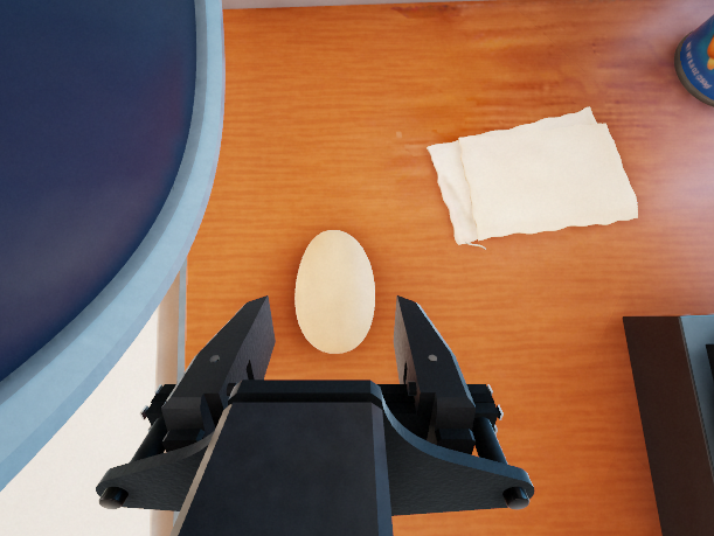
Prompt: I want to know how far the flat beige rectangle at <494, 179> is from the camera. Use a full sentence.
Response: The flat beige rectangle at <494, 179> is at a depth of 19.6 centimetres.

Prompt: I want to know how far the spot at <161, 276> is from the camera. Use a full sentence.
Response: The spot at <161, 276> is at a depth of 7.1 centimetres.

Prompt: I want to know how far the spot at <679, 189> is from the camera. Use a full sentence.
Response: The spot at <679, 189> is at a depth of 20.2 centimetres.

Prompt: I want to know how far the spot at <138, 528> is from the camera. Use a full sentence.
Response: The spot at <138, 528> is at a depth of 17.2 centimetres.

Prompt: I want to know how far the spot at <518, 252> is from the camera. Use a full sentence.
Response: The spot at <518, 252> is at a depth of 19.2 centimetres.

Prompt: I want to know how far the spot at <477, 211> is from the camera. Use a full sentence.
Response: The spot at <477, 211> is at a depth of 19.2 centimetres.

